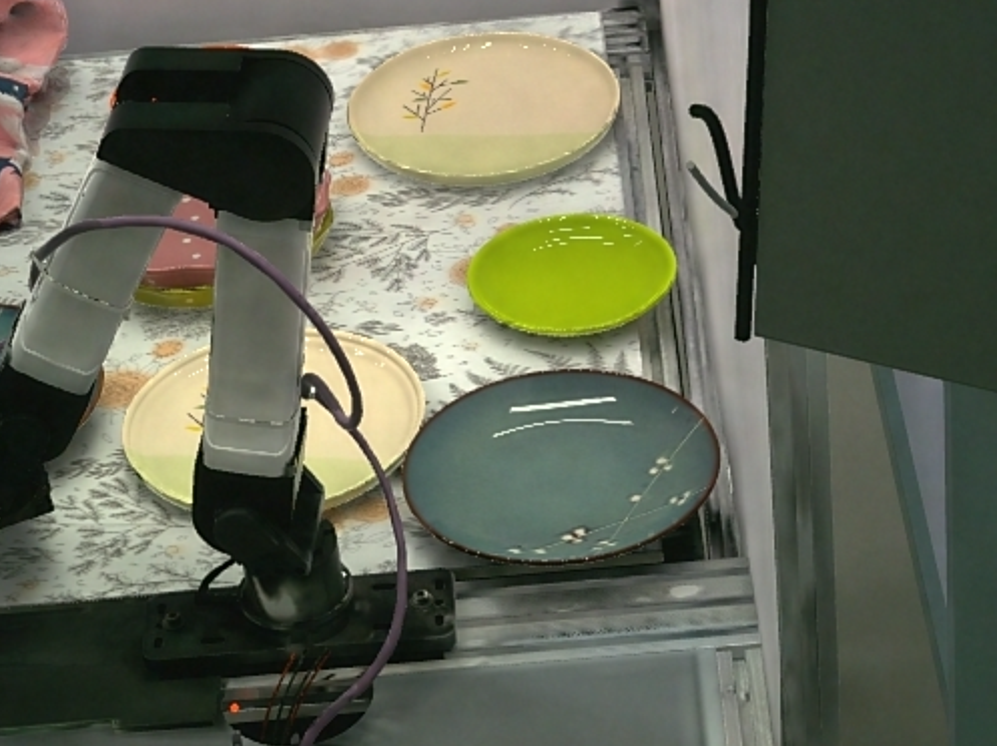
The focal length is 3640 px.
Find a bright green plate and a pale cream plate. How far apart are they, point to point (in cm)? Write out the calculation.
Bright green plate: pixel (524, 265), depth ≈ 266.5 cm
Pale cream plate: pixel (522, 103), depth ≈ 284.4 cm
Difference across the image ≈ 13.3 cm
Depth difference = 284.4 − 266.5 = 17.9 cm
Total distance = √(difference across the image² + depth difference²) = √(13.3² + 17.9²) = 22.3 cm
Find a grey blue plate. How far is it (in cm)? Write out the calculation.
Position in the image: (506, 454)
Opposite edges: (401, 467), (719, 467)
Span in pixels = 719 − 401 = 318 px
Actual span ≈ 21.3 cm
Depth = focal length × actual span / span in pixels = 3640 × 21.3 / 318 = 243.8 cm
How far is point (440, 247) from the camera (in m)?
2.705
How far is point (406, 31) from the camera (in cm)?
296.5
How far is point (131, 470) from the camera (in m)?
2.512
